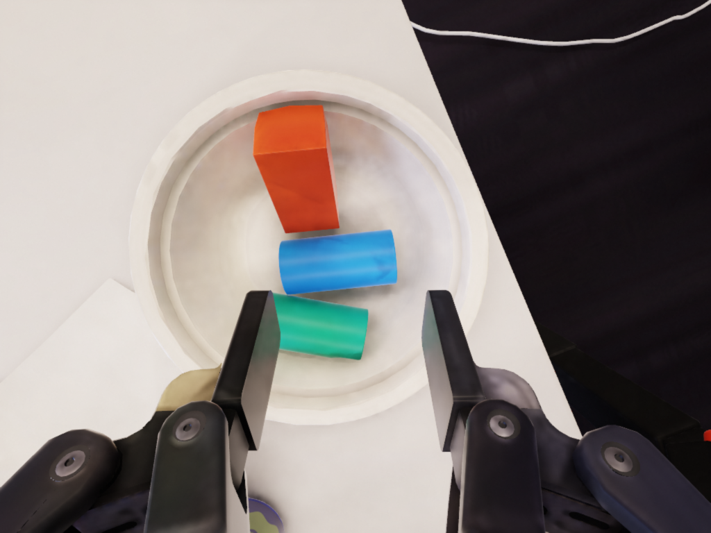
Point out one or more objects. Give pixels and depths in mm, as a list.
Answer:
- blue cylinder (298, 264): 187 mm
- green cylinder (343, 334): 190 mm
- red block (308, 171): 157 mm

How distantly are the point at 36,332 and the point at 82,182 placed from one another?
9.7 centimetres

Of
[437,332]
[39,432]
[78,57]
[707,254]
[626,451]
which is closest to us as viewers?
[626,451]

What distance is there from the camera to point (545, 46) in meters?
0.906

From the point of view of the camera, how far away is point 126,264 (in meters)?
0.223

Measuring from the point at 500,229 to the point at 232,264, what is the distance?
87.8 cm

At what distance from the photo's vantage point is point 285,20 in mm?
205

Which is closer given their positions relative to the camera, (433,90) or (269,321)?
(269,321)

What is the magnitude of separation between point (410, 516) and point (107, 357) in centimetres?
21.7

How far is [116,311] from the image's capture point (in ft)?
0.741

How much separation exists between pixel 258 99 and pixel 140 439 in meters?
0.132

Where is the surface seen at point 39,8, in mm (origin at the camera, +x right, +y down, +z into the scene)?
(-172, -140, 204)

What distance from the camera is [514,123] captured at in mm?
931

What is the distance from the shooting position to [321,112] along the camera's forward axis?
0.514 feet

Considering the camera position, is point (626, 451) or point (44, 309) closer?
point (626, 451)

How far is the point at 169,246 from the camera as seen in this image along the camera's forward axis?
0.172 meters

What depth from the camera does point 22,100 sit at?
21.1cm

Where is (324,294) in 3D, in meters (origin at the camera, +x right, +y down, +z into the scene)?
(-0.018, 0.016, 0.219)
